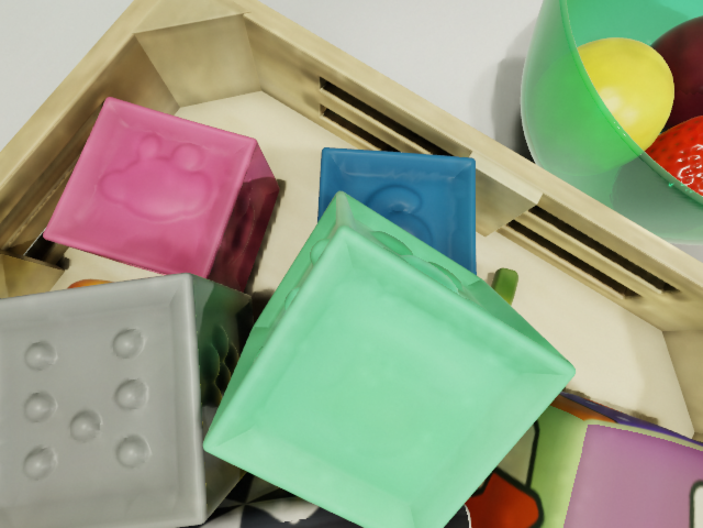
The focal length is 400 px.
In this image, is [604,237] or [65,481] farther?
[604,237]

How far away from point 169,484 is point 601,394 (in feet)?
0.589

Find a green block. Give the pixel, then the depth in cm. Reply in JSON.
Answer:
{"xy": [403, 337], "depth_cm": 7.8}

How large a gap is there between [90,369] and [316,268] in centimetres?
6.4

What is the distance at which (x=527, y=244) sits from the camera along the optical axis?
188mm

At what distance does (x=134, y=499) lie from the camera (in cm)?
8.8

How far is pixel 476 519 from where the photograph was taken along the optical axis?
0.414ft

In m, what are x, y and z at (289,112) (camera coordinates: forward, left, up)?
(0.198, 0.030, 0.074)

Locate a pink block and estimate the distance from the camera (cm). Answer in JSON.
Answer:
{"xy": [152, 180], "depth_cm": 13.5}

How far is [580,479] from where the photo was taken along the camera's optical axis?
0.323 ft

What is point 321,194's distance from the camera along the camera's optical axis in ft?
0.445

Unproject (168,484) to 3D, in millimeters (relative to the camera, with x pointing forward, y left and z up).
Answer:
(89, 40, -49)

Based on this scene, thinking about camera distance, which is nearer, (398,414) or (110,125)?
(398,414)

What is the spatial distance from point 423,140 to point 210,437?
0.136 meters

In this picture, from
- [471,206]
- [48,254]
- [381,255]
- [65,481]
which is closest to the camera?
[381,255]

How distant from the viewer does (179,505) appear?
0.283 ft

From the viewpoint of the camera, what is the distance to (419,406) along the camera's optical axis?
8.2 cm

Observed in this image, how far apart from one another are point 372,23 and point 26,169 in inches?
6.89

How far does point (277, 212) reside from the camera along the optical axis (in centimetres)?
18.8
